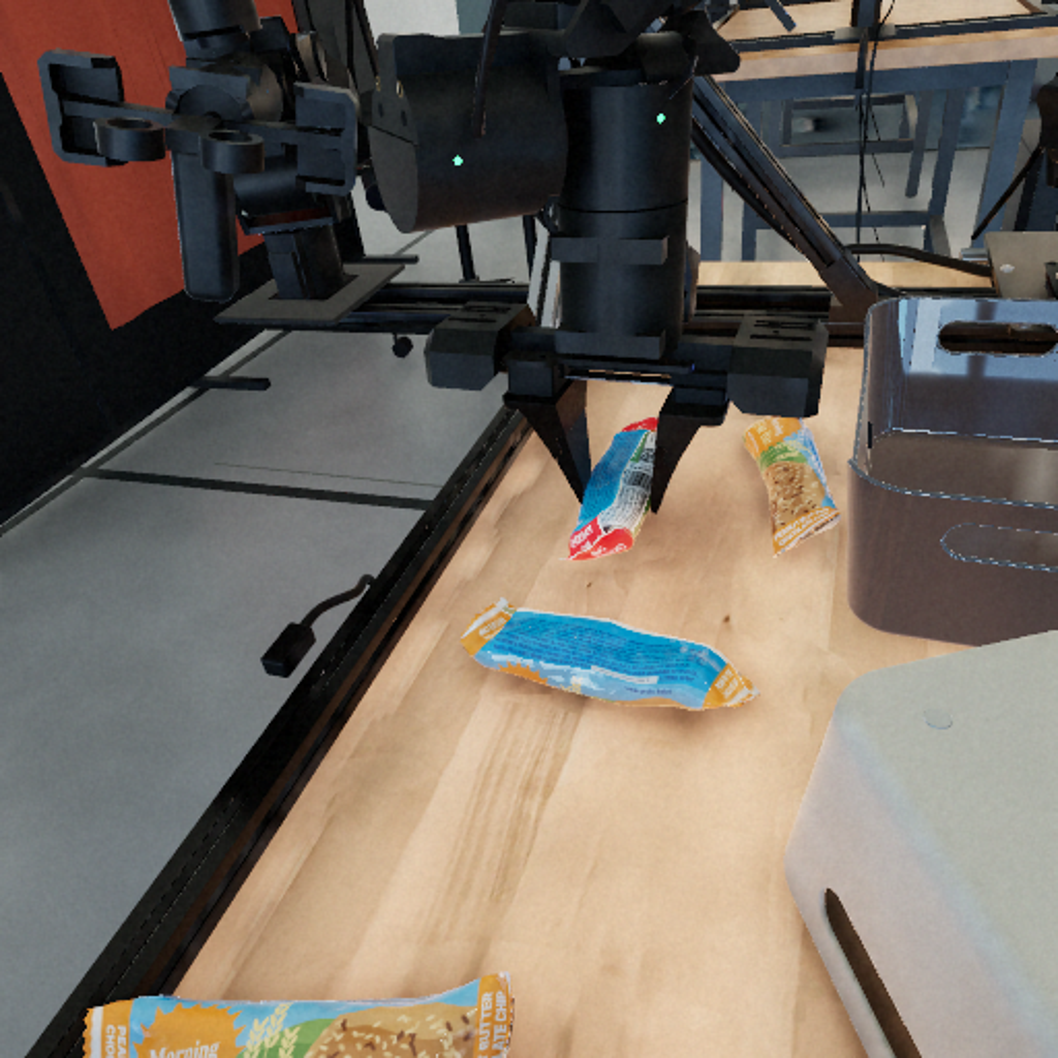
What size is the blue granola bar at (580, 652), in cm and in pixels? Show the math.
Actual size: about 12.3 cm
Edge pixels: (471, 624), (751, 698)
Size in the image = sqrt((751 - 471)^2 + (698 - 624)^2) = 290 px
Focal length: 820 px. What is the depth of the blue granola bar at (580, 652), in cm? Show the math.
Distance from the camera = focal length * actual size / size in the image = 820 * 12.3 / 290 = 34.8 cm
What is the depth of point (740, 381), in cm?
35.4
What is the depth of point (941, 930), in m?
0.193
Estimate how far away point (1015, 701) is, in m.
0.227
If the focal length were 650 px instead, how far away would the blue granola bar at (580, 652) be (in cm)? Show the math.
Distance from the camera = focal length * actual size / size in the image = 650 * 12.3 / 290 = 27.6 cm
